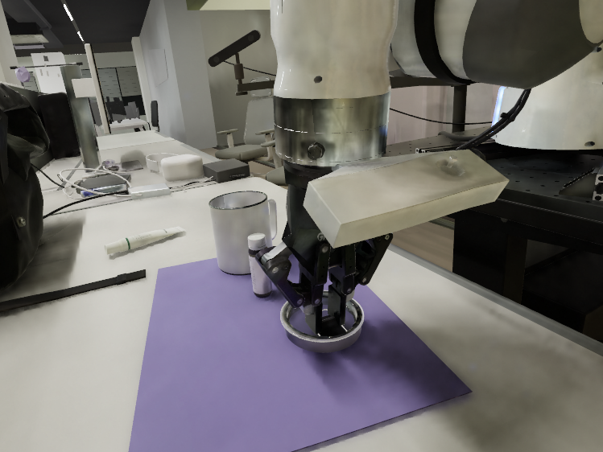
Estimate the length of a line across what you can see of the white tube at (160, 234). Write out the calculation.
True size ≈ 10.5 cm
Edge pixels: (128, 243), (183, 228)
Apparent size = √((183 − 128)² + (243 − 228)²) = 57 px
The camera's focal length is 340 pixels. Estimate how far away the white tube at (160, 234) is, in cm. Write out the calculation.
Depth = focal length × true size ÷ apparent size = 340 × 10.5 ÷ 57 = 62.6 cm
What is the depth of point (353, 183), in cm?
20.5
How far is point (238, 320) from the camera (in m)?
0.384
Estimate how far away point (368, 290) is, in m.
0.413
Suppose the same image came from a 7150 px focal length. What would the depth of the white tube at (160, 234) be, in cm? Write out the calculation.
Depth = focal length × true size ÷ apparent size = 7150 × 10.5 ÷ 57 = 1317.1 cm
